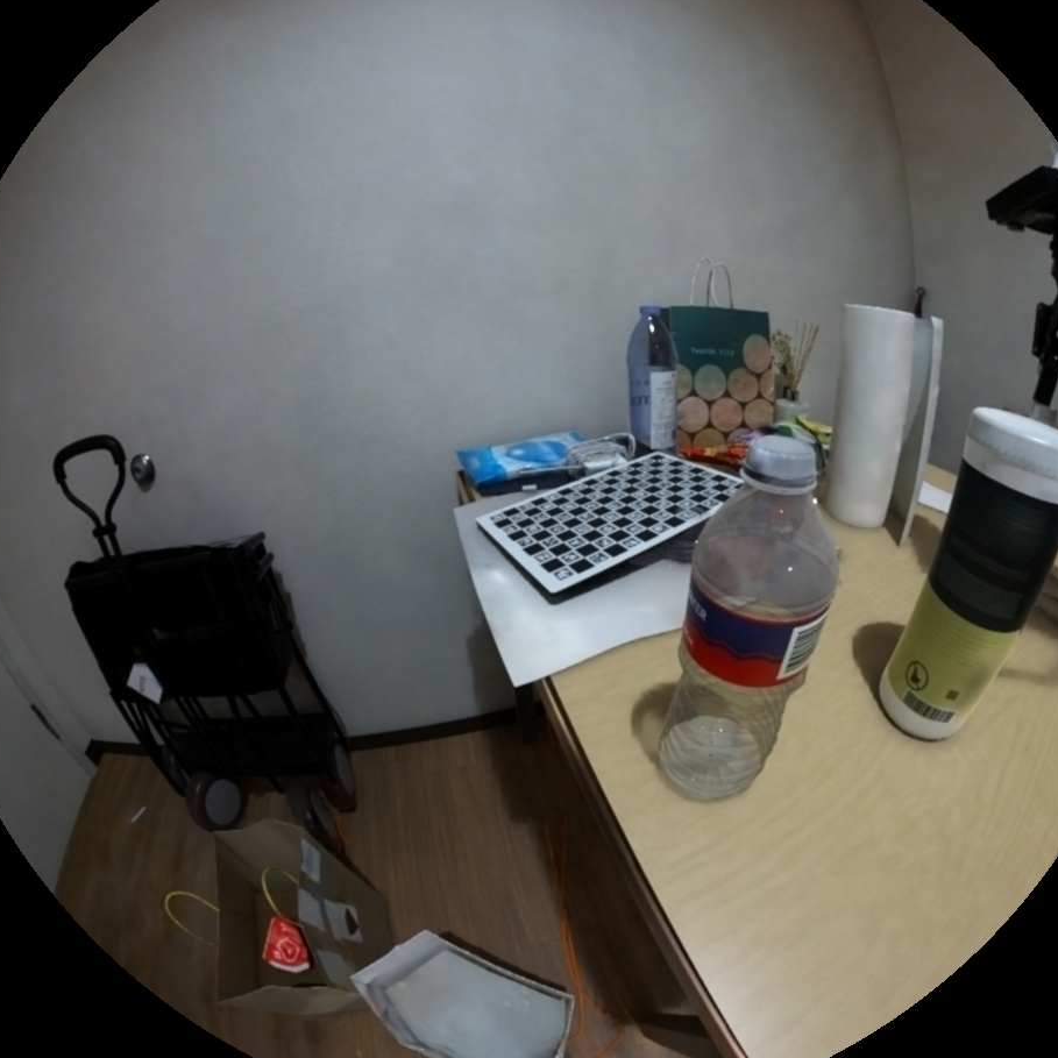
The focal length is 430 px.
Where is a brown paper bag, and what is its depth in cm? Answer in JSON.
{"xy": [319, 925], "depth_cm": 35.0}
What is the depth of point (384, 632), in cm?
88.5
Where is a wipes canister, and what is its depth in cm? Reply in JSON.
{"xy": [963, 612], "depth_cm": 15.9}
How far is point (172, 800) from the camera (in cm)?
70.7
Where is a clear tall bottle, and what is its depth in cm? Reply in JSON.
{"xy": [647, 413], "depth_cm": 63.3}
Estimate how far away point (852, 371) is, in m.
0.417
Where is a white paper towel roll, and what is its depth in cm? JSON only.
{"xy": [901, 378], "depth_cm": 37.4}
